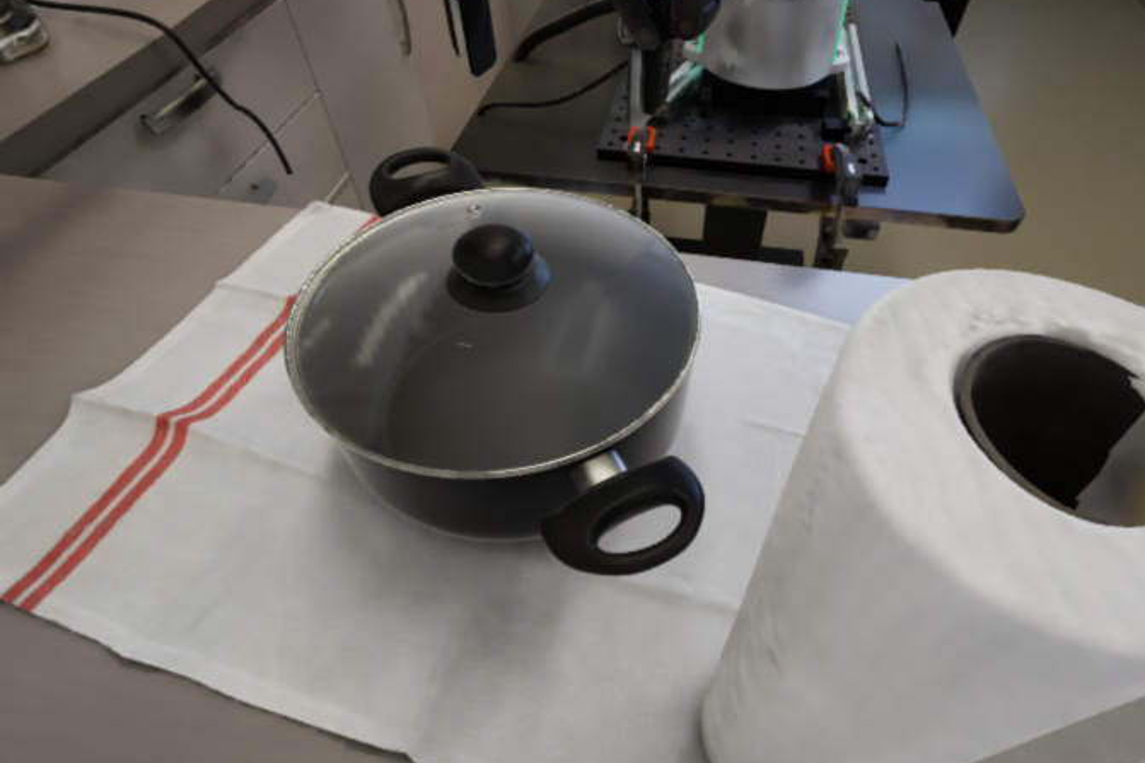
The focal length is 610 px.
Question: How much is the width of the clear glass lid? Measure in mm.
Answer: 242 millimetres.

Question: Depth reading at the clear glass lid? Measure in mm.
Answer: 336 millimetres.

Question: Depth to the black pot located at (x=494, y=506), please. Measure in mm.
Answer: 332 millimetres.

